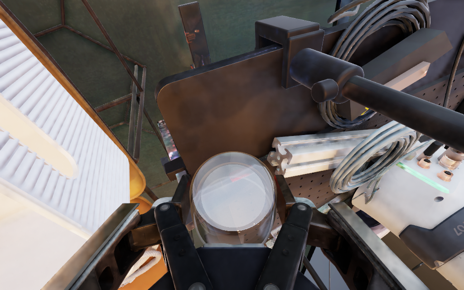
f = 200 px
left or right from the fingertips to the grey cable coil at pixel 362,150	right
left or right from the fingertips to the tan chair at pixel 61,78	left
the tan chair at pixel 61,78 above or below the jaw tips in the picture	above
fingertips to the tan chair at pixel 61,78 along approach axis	10.9 cm
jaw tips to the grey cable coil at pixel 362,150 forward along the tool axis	7.9 cm
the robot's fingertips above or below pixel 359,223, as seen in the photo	above
